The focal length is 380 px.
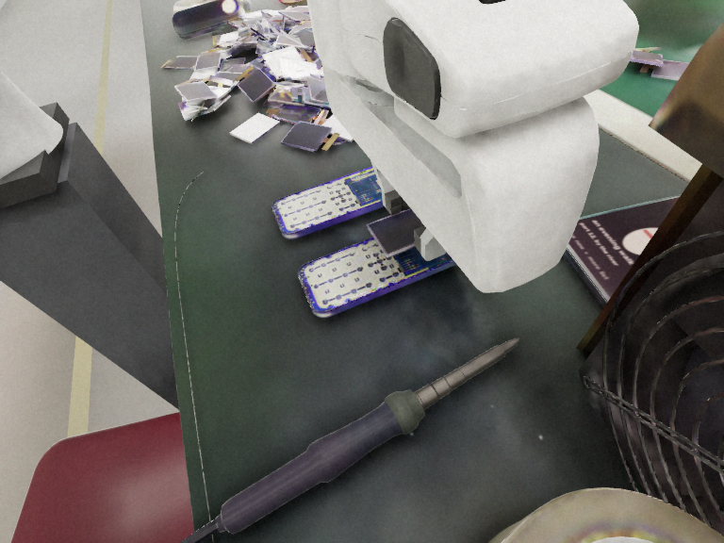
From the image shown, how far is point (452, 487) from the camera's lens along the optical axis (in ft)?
0.625

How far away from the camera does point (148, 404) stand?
106.6 cm

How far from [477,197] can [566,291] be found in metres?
0.162

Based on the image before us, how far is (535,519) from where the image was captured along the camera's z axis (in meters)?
0.124

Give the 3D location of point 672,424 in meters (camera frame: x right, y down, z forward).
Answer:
(0.119, 0.059, 0.147)

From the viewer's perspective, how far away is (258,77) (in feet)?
1.501

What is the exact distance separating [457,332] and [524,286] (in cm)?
6.0

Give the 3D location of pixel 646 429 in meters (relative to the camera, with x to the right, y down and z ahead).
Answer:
(0.134, 0.074, 0.180)

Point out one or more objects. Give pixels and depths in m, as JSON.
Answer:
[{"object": "soldering iron", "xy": [317, 470], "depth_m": 0.185}, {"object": "phone circuit board", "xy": [337, 196], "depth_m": 0.328}]

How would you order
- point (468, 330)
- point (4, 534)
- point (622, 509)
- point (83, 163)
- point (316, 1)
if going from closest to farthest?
point (622, 509)
point (316, 1)
point (468, 330)
point (83, 163)
point (4, 534)

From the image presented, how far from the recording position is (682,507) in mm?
150

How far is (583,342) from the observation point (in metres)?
0.221

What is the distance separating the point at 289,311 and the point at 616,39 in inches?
8.76

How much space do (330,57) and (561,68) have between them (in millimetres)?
89

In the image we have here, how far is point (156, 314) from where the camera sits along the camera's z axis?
0.596 meters

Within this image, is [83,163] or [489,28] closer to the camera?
[489,28]

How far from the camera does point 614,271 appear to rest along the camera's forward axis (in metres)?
0.248

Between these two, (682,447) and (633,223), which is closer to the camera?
(682,447)
